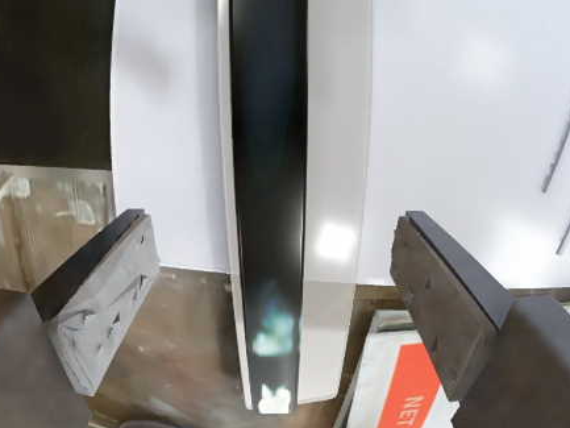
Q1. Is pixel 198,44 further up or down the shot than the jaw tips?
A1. Pixel 198,44 is further up in the shot.

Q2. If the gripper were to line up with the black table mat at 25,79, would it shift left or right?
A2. My answer: left.

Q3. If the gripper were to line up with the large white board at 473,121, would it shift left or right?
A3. My answer: right.

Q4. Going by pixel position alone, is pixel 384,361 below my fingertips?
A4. Yes.

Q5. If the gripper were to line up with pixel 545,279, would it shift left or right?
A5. My answer: right.

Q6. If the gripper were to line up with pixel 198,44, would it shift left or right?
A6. My answer: left.

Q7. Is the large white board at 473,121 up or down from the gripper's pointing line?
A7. It's up.

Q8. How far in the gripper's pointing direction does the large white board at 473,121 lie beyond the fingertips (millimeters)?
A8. About 63 millimeters.

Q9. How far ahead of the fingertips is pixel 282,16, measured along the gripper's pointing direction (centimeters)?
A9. About 4.8 centimeters along the axis.

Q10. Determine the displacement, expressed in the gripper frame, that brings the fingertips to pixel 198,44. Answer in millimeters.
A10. Move 30 millimeters left, 50 millimeters up and 63 millimeters forward.

